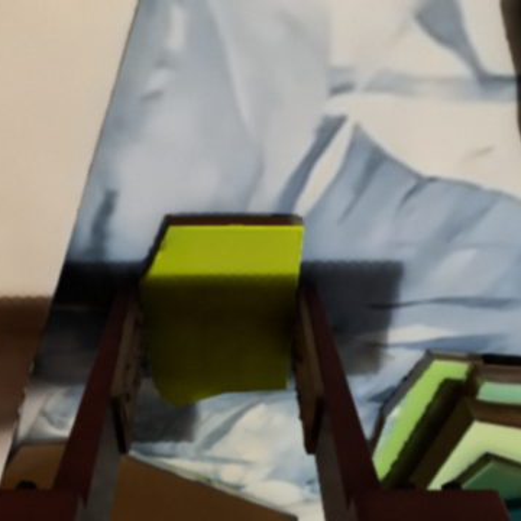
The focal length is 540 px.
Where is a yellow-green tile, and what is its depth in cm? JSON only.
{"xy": [197, 272], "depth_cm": 14.3}
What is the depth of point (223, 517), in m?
0.220
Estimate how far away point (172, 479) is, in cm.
20.4
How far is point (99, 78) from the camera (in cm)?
10.5
